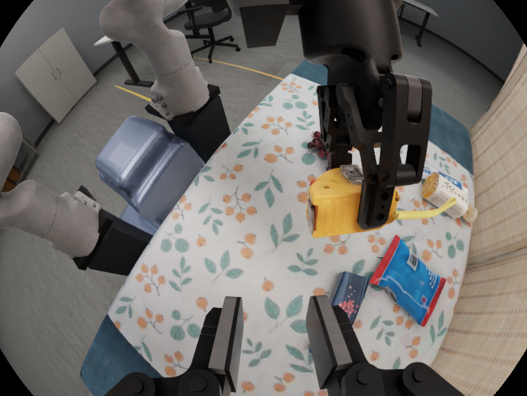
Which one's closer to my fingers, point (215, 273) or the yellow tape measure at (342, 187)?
the yellow tape measure
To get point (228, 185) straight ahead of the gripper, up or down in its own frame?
down
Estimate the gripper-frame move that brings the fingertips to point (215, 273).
10.1 cm to the left, then 18.3 cm down, then 26.7 cm forward
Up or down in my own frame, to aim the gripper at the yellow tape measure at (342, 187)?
up
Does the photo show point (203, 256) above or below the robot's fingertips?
above
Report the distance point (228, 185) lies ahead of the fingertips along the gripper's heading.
around 39.3 cm
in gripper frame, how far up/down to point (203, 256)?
15.8 cm down
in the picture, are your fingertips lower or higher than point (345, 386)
higher
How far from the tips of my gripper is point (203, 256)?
around 35.4 cm
